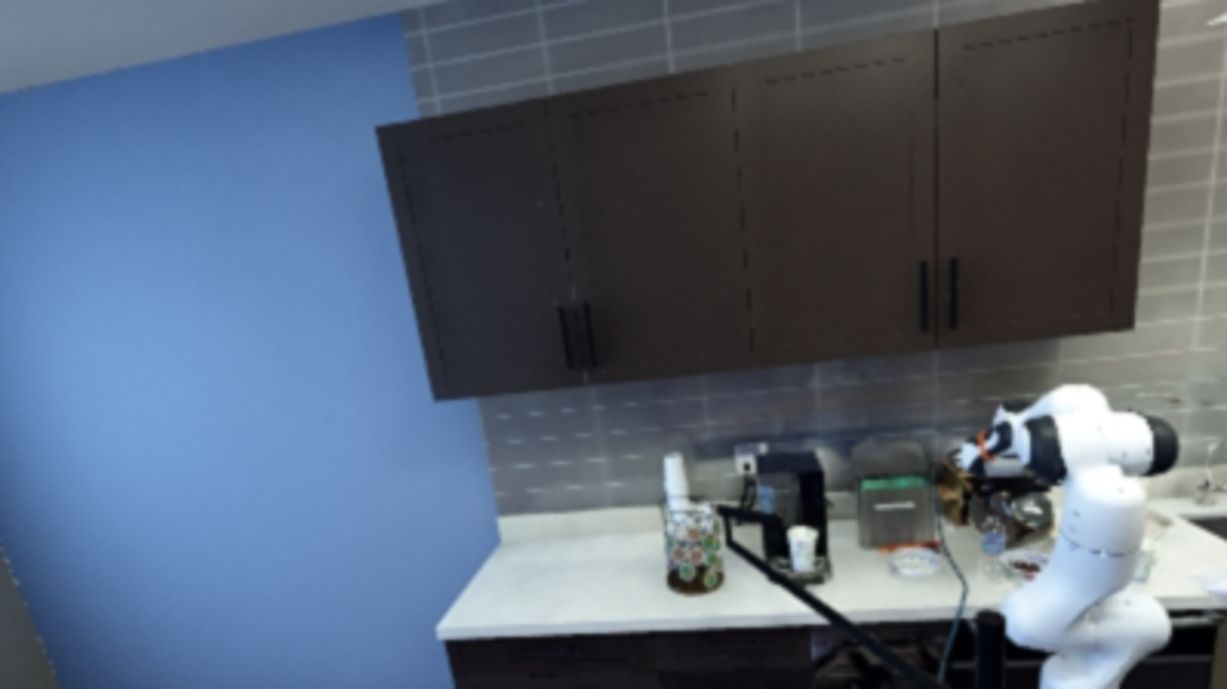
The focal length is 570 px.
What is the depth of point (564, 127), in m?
1.64
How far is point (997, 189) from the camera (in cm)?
156.5
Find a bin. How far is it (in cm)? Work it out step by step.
Position in the image: (896, 465)
Endpoints: (892, 443), (900, 544)
Span in pixels = √((900 - 892)² + (544 - 443)²) = 101 px
Physical span ≈ 34.0 cm
Distance = focal length × physical span / span in pixels = 570 × 34.0 / 101 = 191.9 cm
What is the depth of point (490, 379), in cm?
186.1
